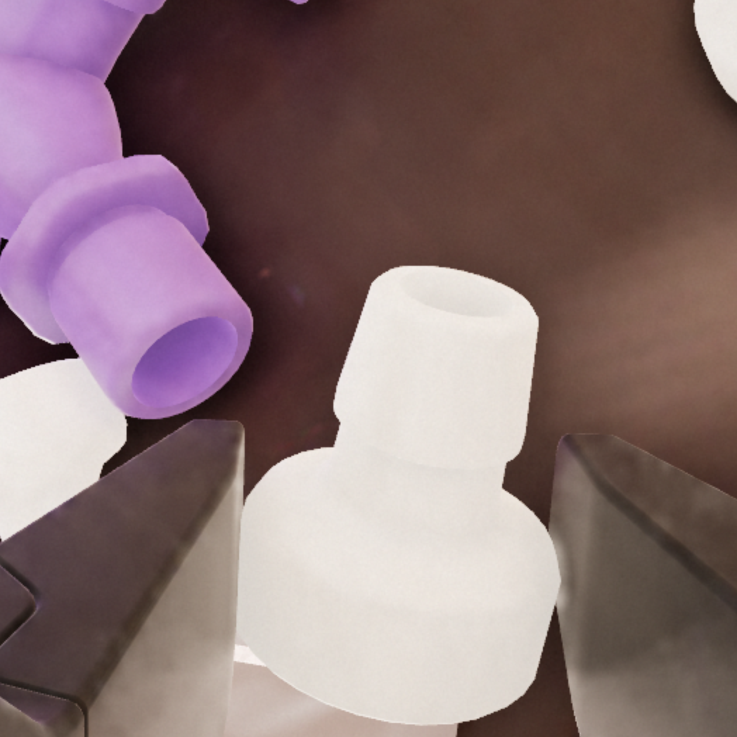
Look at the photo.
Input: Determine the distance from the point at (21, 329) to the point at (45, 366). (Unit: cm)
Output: Somewhere around 3.3 centimetres.
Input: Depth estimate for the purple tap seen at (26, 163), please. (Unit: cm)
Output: Approximately 16.5 centimetres.
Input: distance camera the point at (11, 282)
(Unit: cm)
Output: The depth is 15.9 centimetres.
